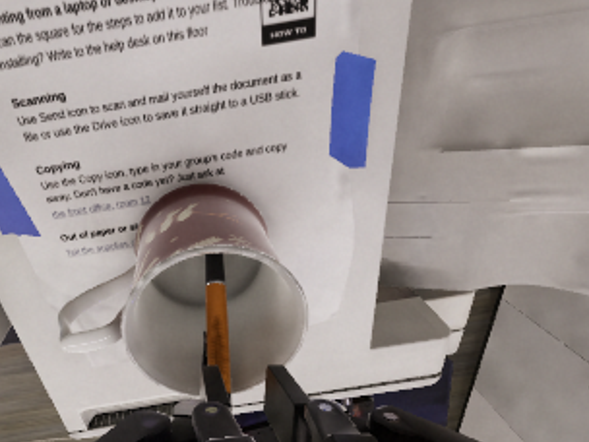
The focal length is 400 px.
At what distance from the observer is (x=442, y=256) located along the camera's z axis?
404 mm

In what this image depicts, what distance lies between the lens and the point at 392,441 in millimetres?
113

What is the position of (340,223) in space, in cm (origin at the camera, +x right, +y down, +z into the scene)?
(2.4, 0.7, 29.2)

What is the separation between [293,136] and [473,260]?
22.7 cm

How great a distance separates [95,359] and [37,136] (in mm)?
155

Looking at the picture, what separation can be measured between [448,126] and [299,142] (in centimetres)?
15.8

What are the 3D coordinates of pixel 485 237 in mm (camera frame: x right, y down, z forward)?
(151, 24, 394)

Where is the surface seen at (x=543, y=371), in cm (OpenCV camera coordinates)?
(78.0, 52.3, 145.8)

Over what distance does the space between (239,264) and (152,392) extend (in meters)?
0.142

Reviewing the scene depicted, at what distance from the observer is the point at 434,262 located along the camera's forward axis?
0.407 metres

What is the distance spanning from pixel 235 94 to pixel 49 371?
0.794ft

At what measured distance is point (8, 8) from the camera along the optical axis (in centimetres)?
19.6

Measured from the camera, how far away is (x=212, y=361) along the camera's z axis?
0.646ft

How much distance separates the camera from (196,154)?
24.7 cm

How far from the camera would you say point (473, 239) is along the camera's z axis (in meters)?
0.394

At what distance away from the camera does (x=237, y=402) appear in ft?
1.080

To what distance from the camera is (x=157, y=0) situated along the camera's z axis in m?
0.217
